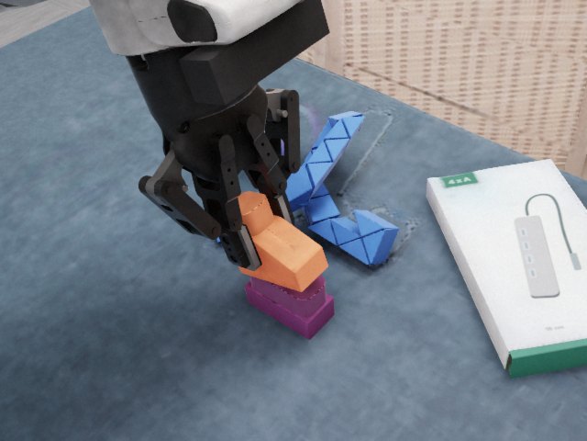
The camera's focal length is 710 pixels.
which one closer to camera, the orange block located at x=302, y=263 or point x=359, y=61?
The orange block located at x=302, y=263.
Report the depth value at the blue snake puzzle located at x=371, y=235. [inches] A rough figure will do.
22 inches.
Which sits in front relative to the camera, point x=287, y=295 or point x=541, y=34?
Point x=287, y=295.
